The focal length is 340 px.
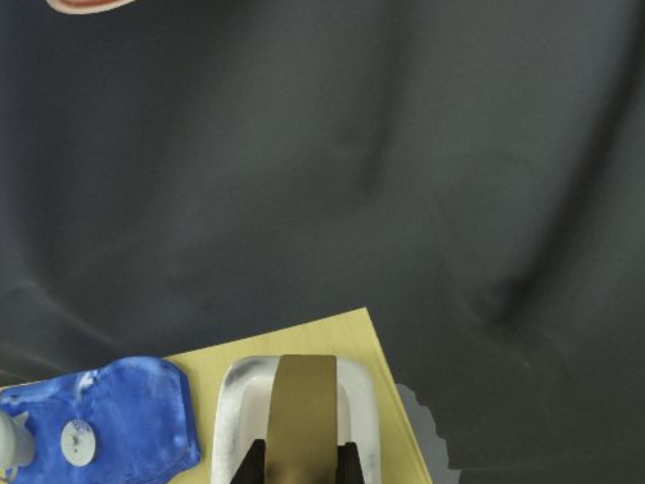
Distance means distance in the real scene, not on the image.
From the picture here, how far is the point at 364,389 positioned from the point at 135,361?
302 millimetres

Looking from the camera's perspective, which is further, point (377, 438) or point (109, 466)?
point (109, 466)

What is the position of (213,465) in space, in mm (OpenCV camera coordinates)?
(-82, 162, 203)

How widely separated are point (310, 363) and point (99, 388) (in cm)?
39.9

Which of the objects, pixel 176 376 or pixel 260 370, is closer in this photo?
pixel 260 370

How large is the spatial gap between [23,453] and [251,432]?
1.243ft

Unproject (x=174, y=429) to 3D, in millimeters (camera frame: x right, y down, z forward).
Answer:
(-171, 209, 319)

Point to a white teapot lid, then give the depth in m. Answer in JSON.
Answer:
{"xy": [81, 452], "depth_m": 0.288}

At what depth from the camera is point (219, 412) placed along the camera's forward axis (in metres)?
0.228

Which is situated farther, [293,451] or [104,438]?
[104,438]

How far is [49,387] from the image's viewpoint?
34.1 cm

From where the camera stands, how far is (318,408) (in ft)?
0.344

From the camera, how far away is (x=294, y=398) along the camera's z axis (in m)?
0.108

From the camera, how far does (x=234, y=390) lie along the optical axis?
0.783ft

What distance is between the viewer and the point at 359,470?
8.7cm

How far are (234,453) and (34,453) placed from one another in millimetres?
384

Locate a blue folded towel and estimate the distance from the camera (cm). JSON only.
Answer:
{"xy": [152, 393], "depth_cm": 34.5}

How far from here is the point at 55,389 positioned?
33.7 cm

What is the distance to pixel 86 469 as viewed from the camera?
0.290m

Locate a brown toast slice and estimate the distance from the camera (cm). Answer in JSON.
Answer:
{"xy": [314, 432], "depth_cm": 9.8}
